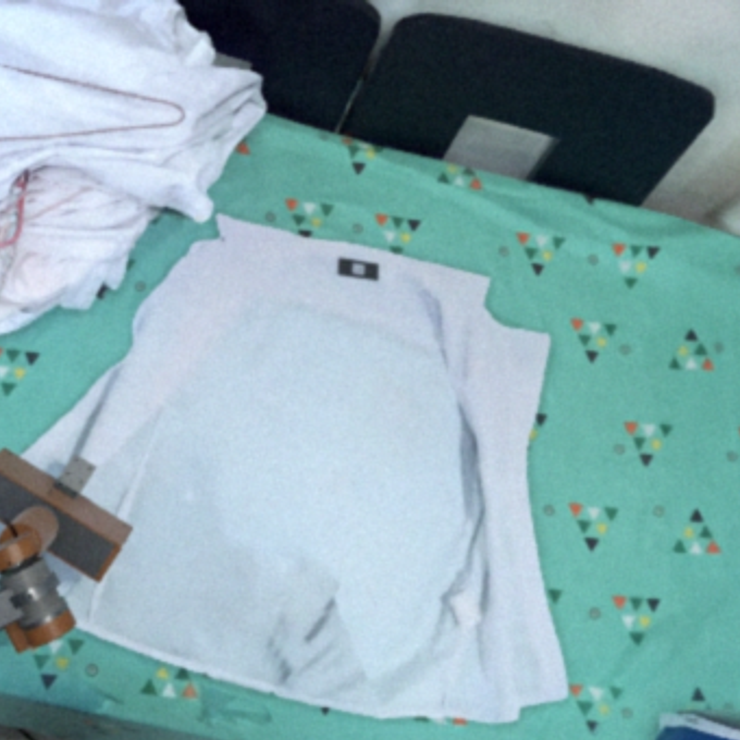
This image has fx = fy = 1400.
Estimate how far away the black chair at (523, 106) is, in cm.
175.4
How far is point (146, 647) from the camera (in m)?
1.549
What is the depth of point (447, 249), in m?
1.790
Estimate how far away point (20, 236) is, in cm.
159.2
